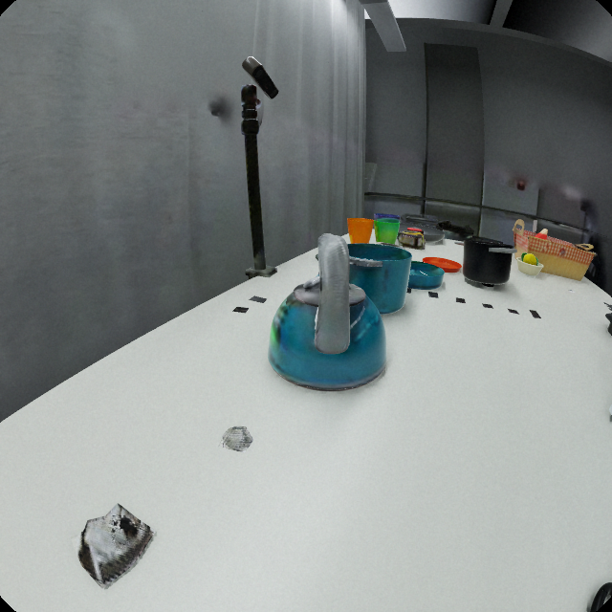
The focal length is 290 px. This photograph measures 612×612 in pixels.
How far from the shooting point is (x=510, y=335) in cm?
34.0

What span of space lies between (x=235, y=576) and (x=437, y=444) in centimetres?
16.7

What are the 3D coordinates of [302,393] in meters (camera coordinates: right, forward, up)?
(-0.003, 0.251, -0.078)

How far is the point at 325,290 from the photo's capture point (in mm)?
221

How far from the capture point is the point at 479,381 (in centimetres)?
25.6

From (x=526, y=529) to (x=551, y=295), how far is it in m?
0.585

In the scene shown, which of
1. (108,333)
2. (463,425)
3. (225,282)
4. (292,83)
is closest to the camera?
(463,425)

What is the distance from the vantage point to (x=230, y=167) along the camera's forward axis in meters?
0.818

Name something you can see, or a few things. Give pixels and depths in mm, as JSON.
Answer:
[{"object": "green cup", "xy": [391, 229], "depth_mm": 769}, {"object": "black pot", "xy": [480, 264], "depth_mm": 500}, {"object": "teal kettle", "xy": [334, 331], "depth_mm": 228}, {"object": "tape scrap", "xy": [117, 535], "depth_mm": 108}, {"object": "picnic basket", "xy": [524, 242], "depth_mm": 698}]

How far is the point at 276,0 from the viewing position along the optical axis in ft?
2.309

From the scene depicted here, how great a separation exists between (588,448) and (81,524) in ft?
1.294

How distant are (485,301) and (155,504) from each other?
53.9 cm

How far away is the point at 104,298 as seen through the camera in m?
0.525

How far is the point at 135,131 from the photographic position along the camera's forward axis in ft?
1.609

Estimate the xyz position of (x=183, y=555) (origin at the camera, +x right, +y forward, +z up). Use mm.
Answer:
(-69, 110, -139)

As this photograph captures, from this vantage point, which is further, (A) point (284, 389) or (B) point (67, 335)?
(B) point (67, 335)

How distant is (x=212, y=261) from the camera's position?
838mm

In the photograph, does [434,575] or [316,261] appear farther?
[316,261]
